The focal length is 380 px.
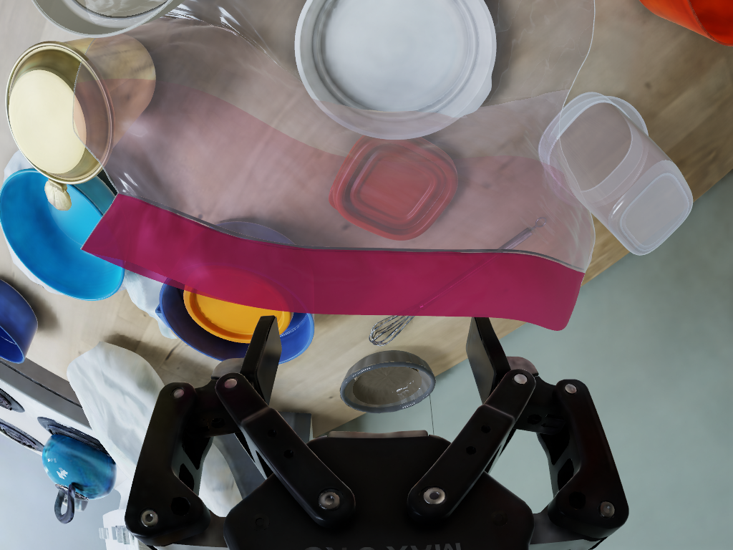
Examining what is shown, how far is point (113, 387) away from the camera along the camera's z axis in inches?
12.12

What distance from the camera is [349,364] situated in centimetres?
36.1

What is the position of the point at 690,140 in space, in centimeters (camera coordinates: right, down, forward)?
(23.5, -9.7, 18.8)

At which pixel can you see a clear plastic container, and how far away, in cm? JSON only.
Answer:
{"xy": [584, 133], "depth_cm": 16.7}

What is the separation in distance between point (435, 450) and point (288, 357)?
7.17 inches

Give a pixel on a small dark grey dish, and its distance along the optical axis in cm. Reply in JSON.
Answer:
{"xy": [404, 387], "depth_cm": 37.4}

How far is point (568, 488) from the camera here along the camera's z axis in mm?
82

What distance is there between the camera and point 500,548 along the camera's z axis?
7.2cm

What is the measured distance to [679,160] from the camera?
0.657ft

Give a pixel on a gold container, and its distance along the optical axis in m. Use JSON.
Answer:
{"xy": [78, 47], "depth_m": 0.106}

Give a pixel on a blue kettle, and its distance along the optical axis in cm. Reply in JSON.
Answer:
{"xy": [58, 454], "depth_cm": 54.3}

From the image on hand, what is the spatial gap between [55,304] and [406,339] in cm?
36.8

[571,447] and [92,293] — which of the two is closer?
[571,447]

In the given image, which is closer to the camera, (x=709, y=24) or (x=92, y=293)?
(x=709, y=24)

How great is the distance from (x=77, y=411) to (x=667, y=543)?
86.8cm

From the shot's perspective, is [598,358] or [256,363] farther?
[598,358]

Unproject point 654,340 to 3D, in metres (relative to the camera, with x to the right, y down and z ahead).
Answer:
(0.218, 0.050, 0.223)

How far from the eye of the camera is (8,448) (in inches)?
35.15

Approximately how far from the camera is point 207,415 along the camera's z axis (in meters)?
0.115

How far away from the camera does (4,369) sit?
18.44 inches

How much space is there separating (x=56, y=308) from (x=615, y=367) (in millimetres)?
532
